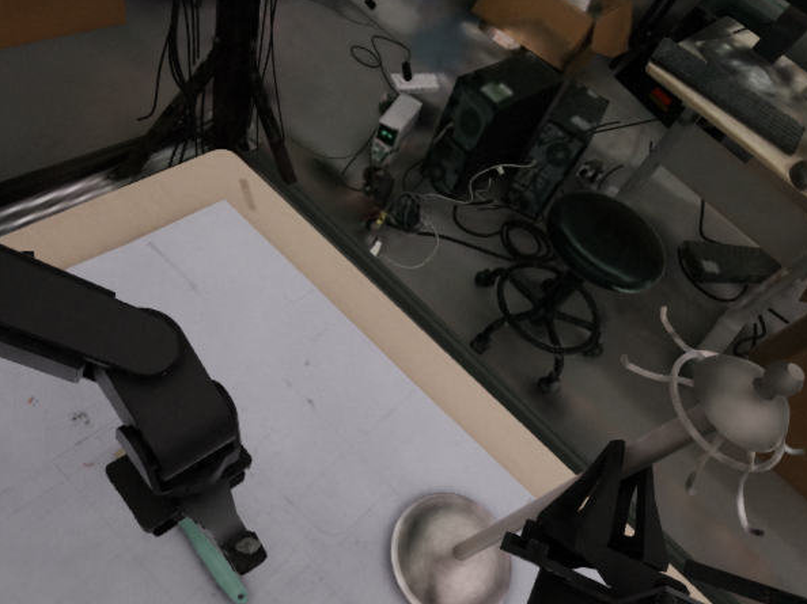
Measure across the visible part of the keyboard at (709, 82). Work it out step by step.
True size ≈ 41.8 cm
Endpoints: (656, 47), (798, 142)
Size in pixels = sqrt((798 - 656)^2 + (142 - 47)^2) = 171 px
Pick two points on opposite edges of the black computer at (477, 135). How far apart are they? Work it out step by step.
True size ≈ 51.1 cm
Endpoints: (444, 193), (527, 51)
Size in pixels = sqrt((527 - 444)^2 + (193 - 51)^2) = 164 px
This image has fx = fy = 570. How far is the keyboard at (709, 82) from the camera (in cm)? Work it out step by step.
Depth = focal length * true size / size in pixels = 570 * 41.8 / 171 = 139.3 cm
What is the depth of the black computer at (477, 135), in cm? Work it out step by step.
Depth = focal length * true size / size in pixels = 570 * 51.1 / 164 = 177.6 cm
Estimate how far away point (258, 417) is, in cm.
67.4
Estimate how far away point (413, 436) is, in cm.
72.0
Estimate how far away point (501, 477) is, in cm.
72.6
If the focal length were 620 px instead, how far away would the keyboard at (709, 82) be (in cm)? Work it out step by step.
Depth = focal length * true size / size in pixels = 620 * 41.8 / 171 = 151.6 cm
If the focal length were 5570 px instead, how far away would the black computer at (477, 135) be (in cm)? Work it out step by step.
Depth = focal length * true size / size in pixels = 5570 * 51.1 / 164 = 1735.5 cm
